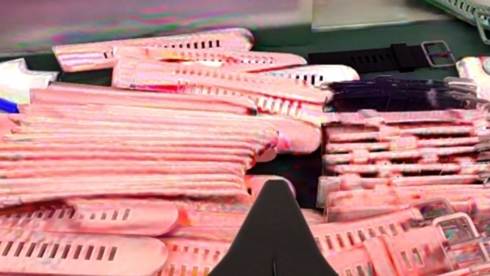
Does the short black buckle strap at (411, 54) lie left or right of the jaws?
right
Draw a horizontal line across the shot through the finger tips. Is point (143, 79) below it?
no
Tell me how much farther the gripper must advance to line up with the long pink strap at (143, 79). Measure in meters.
around 0.167 m
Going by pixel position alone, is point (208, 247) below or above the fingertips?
below
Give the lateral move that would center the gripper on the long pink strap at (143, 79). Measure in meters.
left by 0.080 m
